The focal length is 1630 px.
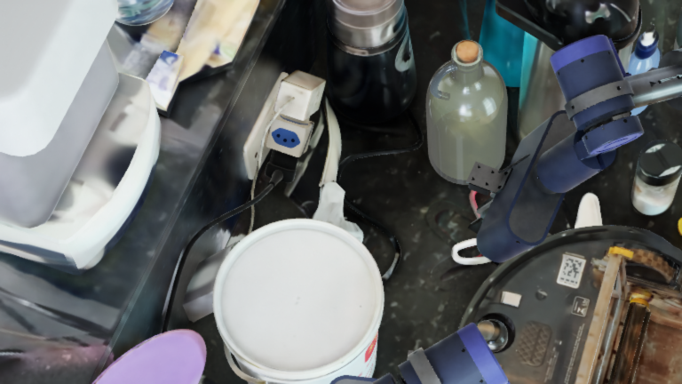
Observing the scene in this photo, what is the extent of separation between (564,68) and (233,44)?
0.441 metres

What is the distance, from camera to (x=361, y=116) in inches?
80.75

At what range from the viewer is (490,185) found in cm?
175.2

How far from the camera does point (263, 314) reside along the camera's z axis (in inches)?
69.48

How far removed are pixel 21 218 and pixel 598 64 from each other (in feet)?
1.937

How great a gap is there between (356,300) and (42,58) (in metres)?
0.488

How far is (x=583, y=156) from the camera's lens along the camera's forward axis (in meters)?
1.589

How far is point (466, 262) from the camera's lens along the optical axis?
1.955 meters

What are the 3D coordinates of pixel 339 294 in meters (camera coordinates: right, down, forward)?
(-0.001, 0.111, 1.771)

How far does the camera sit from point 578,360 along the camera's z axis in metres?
1.807

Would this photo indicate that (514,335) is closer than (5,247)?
No

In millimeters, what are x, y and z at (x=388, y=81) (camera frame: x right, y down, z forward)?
(58, -135, 1992)

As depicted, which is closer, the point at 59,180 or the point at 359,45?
the point at 59,180

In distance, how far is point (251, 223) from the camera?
6.547 ft

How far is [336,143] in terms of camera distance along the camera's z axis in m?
1.986

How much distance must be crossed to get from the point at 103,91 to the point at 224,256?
25.0 cm

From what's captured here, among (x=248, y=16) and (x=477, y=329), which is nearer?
(x=477, y=329)
